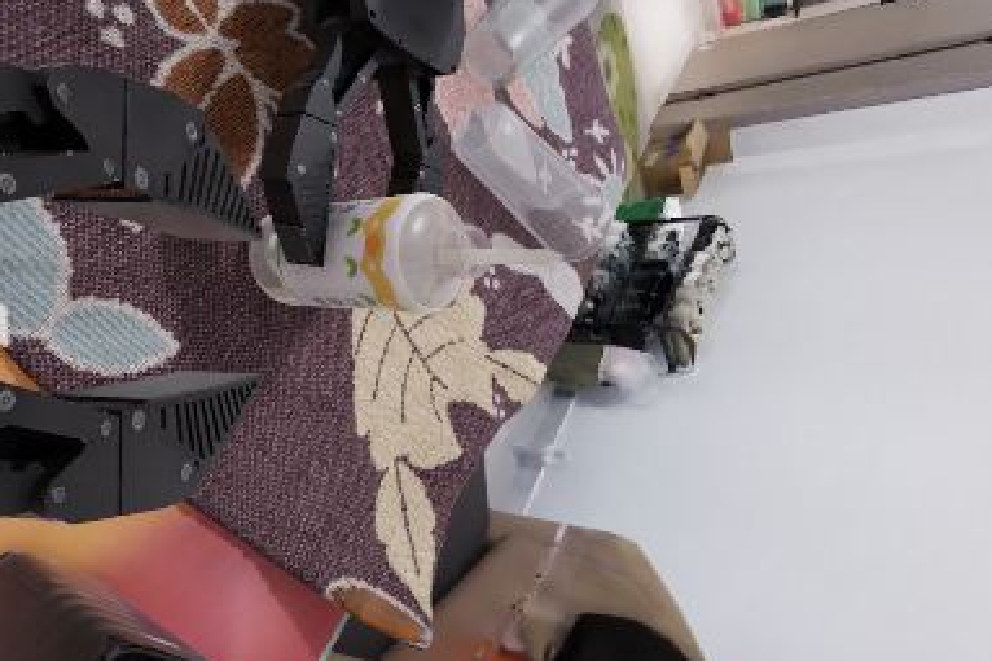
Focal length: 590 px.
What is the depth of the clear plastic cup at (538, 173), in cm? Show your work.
Physical span ≈ 6.9 cm
Edges: (505, 206), (559, 153)
Apparent span = √((559 - 505)² + (206 - 153)²) = 76 px
Distance from the camera = focal length × physical span / apparent span = 590 × 6.9 / 76 = 53.6 cm
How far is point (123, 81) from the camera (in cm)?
12.5
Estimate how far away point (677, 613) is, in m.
0.936
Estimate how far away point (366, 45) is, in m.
0.331
